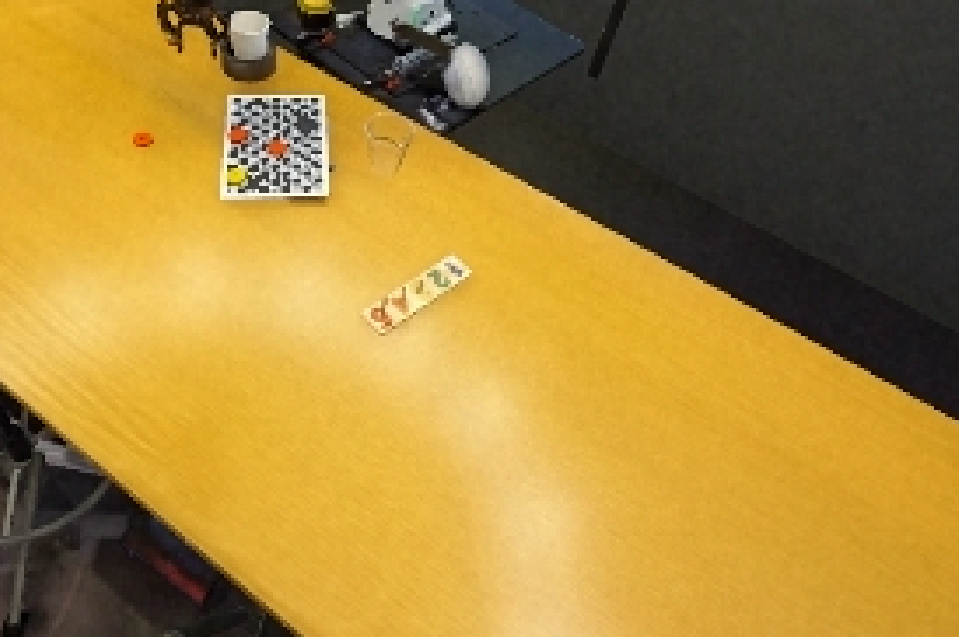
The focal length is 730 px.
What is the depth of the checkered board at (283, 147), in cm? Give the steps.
Actual size ≈ 20.3 cm
Opposite edges: (224, 147), (329, 147)
Size in the image = 329 - 224 = 105 px
Distance = focal length × actual size / size in the image = 730 × 20.3 / 105 = 141.1 cm
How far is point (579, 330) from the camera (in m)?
1.27
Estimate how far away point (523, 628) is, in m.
0.93
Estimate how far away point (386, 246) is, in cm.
133.2
